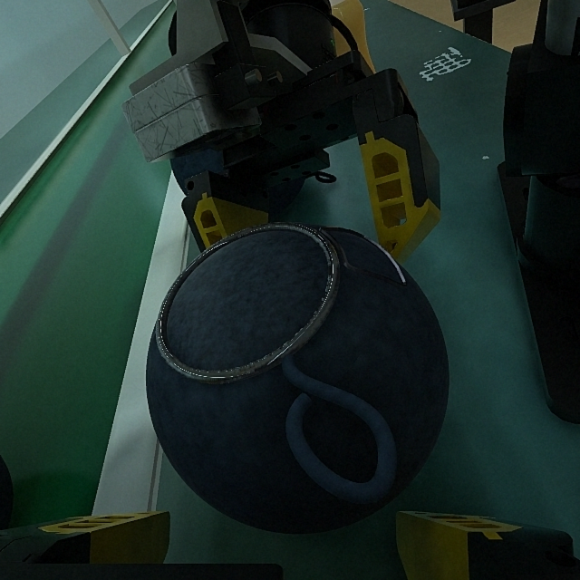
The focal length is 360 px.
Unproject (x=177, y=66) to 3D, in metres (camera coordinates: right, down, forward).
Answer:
(-0.043, -0.084, 0.138)

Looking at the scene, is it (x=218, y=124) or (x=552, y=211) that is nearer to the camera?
(x=218, y=124)

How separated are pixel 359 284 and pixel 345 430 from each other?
4.6 cm

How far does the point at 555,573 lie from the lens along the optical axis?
78mm

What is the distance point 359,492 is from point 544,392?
5.86 inches

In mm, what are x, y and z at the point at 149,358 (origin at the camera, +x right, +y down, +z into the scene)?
(-54, 26, 139)

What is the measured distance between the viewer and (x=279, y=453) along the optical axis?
106mm

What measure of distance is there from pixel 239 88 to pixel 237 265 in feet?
0.208

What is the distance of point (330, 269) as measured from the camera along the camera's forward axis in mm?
120

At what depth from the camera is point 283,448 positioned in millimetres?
106

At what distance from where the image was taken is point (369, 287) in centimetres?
12.1

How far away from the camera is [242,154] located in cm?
22.7

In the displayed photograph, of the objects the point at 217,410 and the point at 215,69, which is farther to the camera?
the point at 215,69

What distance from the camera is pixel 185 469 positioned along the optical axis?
0.408ft

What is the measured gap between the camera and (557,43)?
0.343 feet

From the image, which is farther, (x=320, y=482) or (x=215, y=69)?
(x=215, y=69)

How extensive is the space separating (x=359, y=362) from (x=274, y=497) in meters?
0.049
